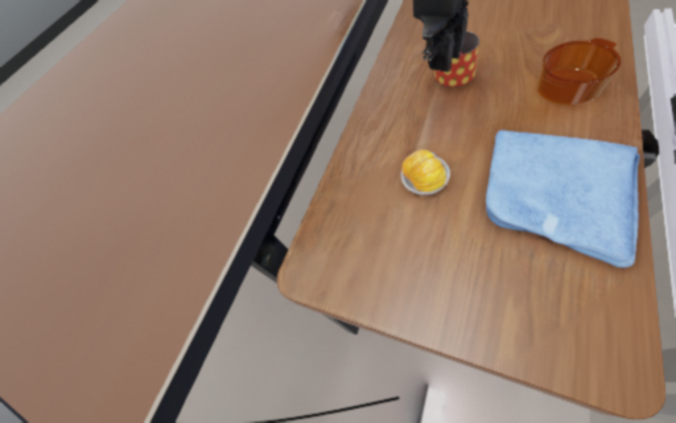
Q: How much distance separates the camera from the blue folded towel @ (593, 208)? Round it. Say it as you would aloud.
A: thirty-two centimetres
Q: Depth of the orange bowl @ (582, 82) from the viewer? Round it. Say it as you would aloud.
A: thirty-seven centimetres
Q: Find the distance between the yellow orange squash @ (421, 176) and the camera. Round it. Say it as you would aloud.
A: thirty-eight centimetres
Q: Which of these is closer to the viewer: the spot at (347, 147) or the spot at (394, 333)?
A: the spot at (394, 333)
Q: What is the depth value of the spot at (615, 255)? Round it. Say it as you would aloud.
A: thirty centimetres
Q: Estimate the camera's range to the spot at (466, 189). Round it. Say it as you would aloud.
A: thirty-nine centimetres
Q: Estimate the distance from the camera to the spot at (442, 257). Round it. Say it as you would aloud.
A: thirty-five centimetres
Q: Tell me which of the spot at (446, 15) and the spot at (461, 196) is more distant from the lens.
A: the spot at (461, 196)
